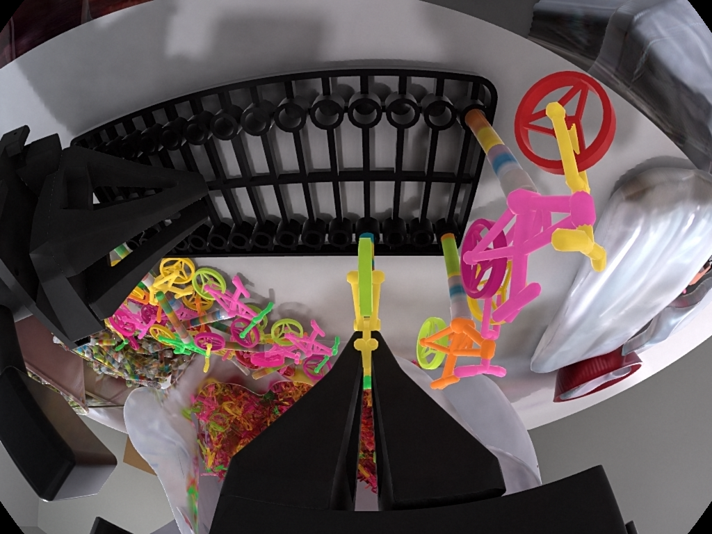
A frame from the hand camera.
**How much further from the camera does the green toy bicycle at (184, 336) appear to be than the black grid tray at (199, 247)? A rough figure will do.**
2 in

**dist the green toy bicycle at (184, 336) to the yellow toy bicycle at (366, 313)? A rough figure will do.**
8 in

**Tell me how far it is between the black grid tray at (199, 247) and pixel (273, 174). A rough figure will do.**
3 in

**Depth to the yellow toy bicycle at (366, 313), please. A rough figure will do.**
4 in

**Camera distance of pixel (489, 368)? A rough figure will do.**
4 in

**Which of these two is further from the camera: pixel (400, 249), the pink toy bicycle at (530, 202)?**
pixel (400, 249)

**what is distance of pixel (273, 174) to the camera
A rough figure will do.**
5 in

